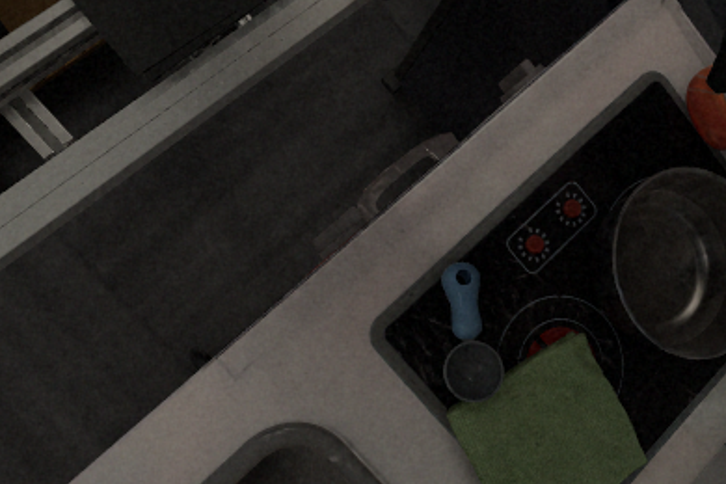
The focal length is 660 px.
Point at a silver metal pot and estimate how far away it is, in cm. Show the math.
Location: (652, 278)
Edges: (653, 348), (716, 174)
Span in pixels = sqrt((716 - 653)**2 + (348 - 174)**2) = 185 px
Physical span ~ 12.0 cm
Distance = focal length * physical span / span in pixels = 660 * 12.0 / 185 = 42.8 cm
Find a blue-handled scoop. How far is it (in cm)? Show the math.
Location: (481, 365)
Edges: (471, 264), (474, 401)
Span in pixels = sqrt((474 - 471)**2 + (401 - 264)**2) = 137 px
Physical span ~ 8.2 cm
Distance = focal length * physical span / span in pixels = 660 * 8.2 / 137 = 39.5 cm
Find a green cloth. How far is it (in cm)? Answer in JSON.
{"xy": [551, 421], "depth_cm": 41.7}
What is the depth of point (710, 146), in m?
0.475
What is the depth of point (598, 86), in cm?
45.7
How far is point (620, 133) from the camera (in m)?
0.455
